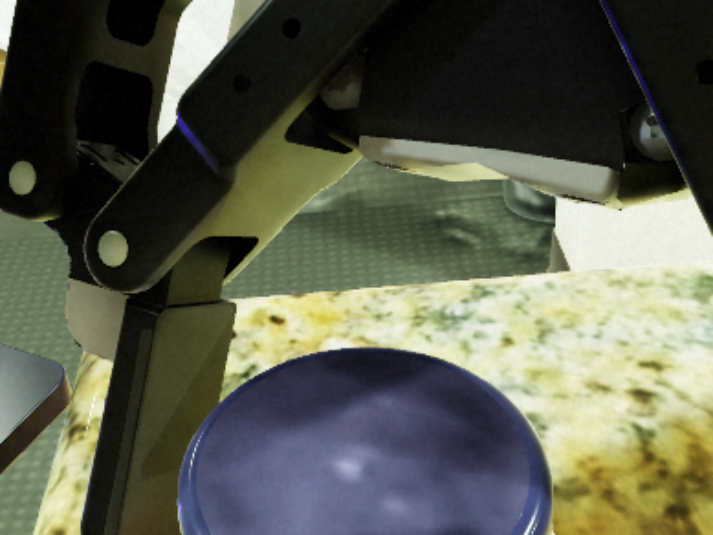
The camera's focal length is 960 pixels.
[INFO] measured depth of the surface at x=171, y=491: 143 mm
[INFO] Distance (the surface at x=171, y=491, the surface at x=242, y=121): 60 mm
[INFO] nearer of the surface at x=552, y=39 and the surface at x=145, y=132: The surface at x=552, y=39
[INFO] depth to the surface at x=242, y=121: 115 mm
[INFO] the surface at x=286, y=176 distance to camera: 131 mm
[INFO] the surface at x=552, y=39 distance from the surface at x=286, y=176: 41 mm
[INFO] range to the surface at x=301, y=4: 112 mm
